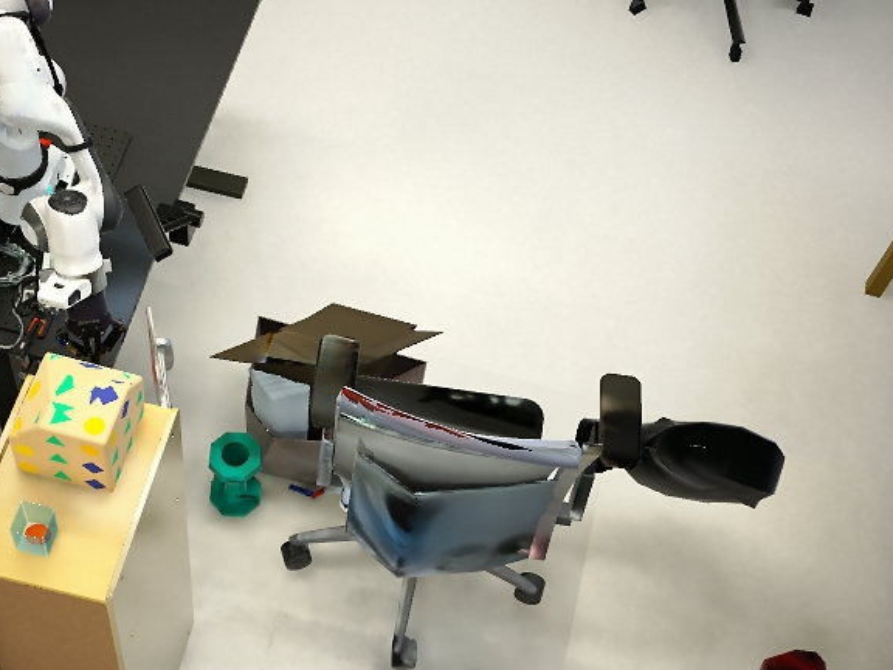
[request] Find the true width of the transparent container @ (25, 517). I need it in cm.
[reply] 8
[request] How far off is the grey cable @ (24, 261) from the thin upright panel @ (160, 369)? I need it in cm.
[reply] 60
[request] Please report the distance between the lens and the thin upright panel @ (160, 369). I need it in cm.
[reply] 255
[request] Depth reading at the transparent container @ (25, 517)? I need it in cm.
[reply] 232
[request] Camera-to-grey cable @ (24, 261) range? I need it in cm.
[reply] 297
